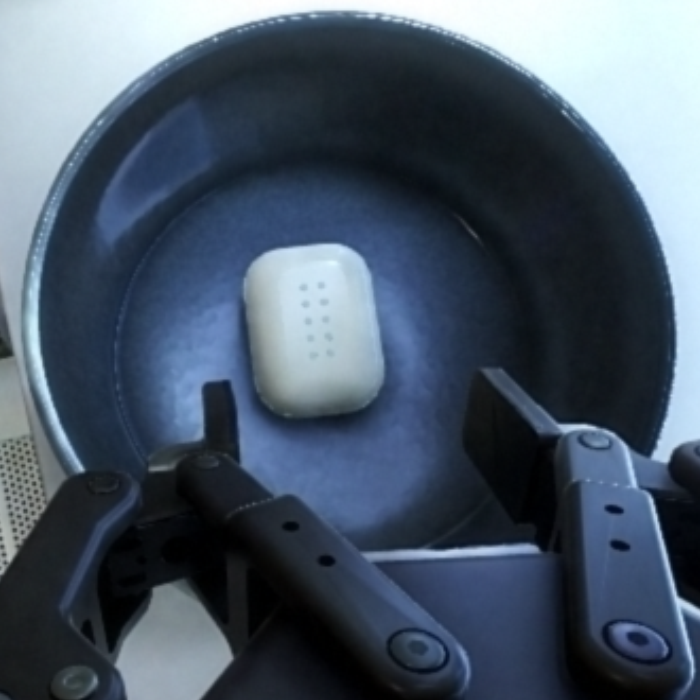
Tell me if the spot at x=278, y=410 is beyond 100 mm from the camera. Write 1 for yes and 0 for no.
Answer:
1
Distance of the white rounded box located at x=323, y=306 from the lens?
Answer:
235 mm
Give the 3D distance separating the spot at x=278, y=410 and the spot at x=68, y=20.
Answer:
184 mm
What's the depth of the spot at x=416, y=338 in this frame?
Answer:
255 mm
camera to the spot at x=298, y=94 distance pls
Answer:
243 mm
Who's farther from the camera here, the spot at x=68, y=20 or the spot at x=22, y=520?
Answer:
The spot at x=22, y=520
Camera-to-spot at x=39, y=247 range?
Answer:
187 mm
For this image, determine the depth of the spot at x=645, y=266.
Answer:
218 mm
